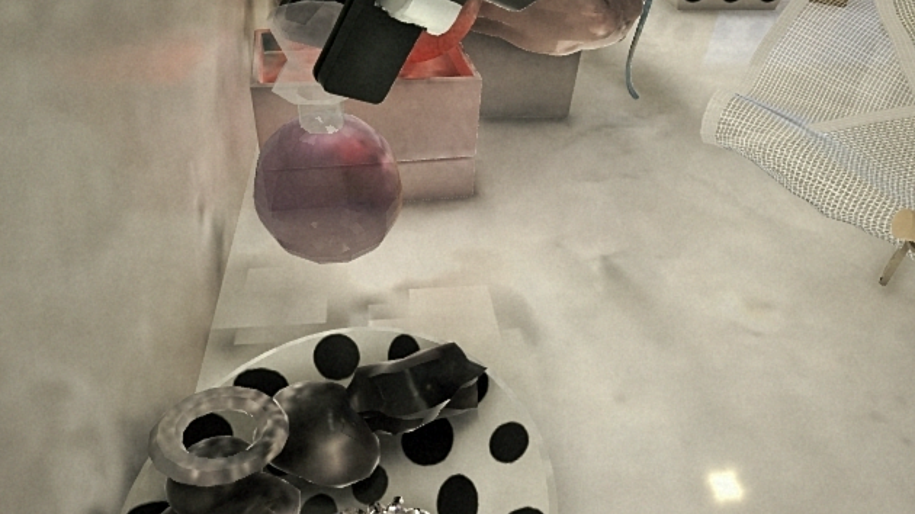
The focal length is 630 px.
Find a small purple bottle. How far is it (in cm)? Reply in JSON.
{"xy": [308, 217], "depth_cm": 18.2}
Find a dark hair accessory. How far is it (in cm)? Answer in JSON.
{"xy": [299, 434], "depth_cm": 15.2}
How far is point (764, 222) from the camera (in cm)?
29.9
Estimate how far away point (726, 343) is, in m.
0.23
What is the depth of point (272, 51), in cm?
30.2
